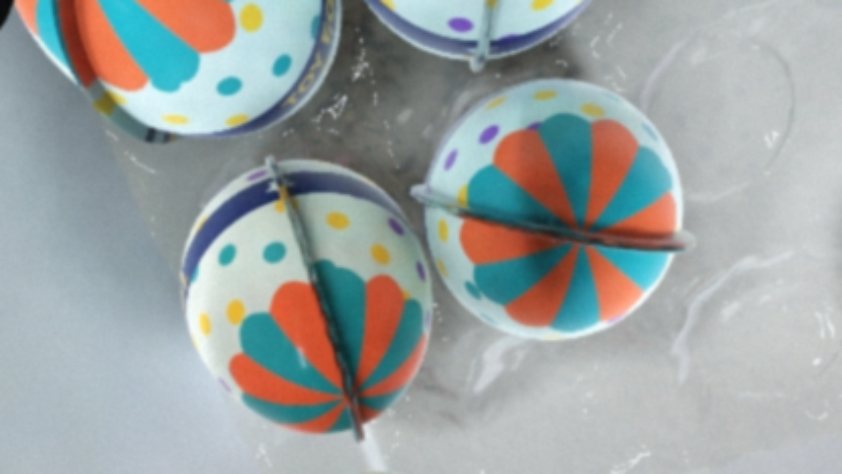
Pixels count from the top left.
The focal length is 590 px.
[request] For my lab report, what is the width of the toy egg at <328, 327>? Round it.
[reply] 5 cm.
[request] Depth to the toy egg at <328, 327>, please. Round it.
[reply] 9 cm.
